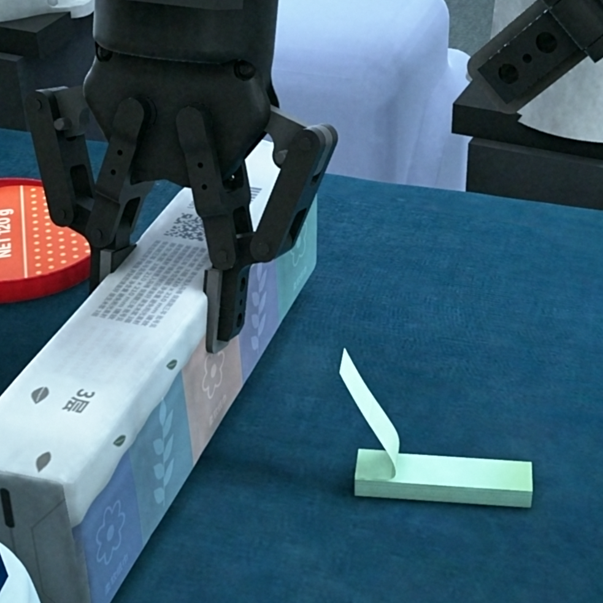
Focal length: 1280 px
Between the surface at <95, 152> and the surface at <318, 556>, which is further from where the shot was taken? Reply in plain English. the surface at <95, 152>
Report the depth value at the surface at <338, 211>. [centimeters] Reply in plain English. It's roughly 76.6 cm from the lens.
Does the surface at <168, 313> appear deeper in the image than the surface at <579, 53>? Answer yes or no. Yes
Where along the depth axis is the surface at <481, 69>, counting from the camera in centimeters? Reply in plain English. Close to 38.4 cm.
Determine whether the surface at <530, 391> is positioned at a distance of less than 45 cm from the camera. Answer yes or no. No
